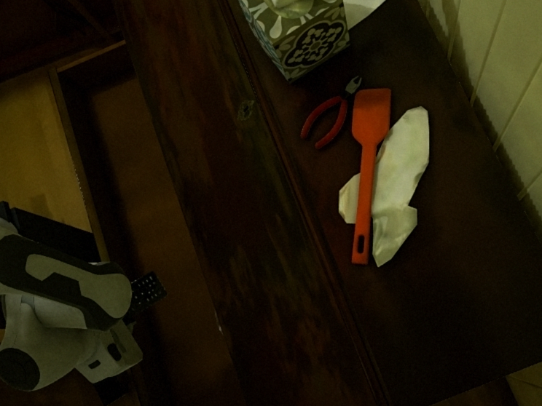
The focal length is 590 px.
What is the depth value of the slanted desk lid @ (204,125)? It's about 1036 mm away.
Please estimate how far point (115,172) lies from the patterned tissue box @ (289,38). That's roughly 840 mm.
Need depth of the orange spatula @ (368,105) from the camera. Estimated at 850 mm.
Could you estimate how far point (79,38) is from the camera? Point (79,38) sits about 2172 mm away.
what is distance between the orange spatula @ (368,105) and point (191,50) ~362 mm
